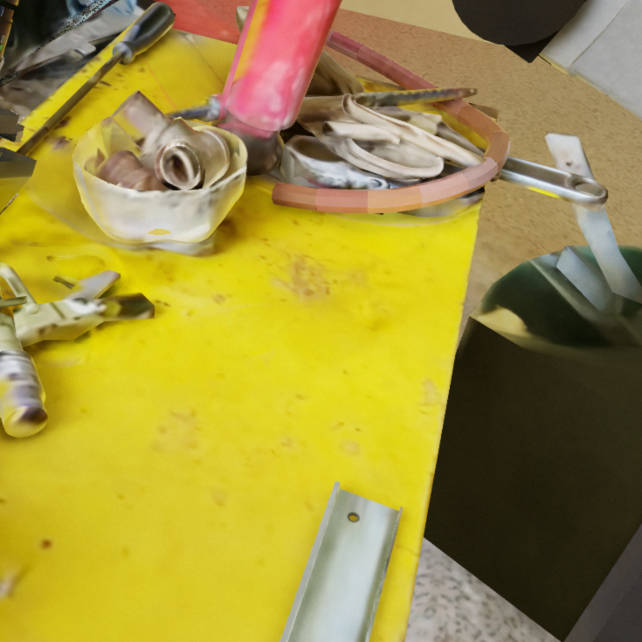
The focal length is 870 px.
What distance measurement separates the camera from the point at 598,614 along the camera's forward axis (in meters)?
0.77

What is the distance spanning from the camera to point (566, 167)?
84.7 cm

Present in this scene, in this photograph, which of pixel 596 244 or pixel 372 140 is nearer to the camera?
pixel 372 140

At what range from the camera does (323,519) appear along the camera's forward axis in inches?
15.67

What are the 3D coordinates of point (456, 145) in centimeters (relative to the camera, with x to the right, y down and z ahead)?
(9.7, -12.6, 63.7)

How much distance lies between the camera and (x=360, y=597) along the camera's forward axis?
396 millimetres

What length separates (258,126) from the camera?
2.093 feet

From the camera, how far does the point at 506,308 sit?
930 millimetres

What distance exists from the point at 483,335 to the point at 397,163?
313 mm

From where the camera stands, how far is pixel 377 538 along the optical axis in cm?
42.3

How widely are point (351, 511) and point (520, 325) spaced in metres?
0.52

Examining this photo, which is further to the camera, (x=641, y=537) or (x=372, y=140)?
(x=641, y=537)

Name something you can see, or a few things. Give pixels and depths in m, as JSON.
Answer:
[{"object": "beige rag", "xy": [389, 141], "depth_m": 0.637}, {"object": "red cylinder", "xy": [300, 7], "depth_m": 0.574}, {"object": "reddish-brown hose", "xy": [455, 107], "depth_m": 0.775}]

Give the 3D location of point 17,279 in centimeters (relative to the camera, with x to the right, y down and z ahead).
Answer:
(-17.2, -2.4, 48.8)

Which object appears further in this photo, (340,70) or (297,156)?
(340,70)

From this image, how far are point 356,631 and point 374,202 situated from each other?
1.050ft

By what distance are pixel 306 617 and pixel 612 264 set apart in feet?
1.92

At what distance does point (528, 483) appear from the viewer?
3.125 feet
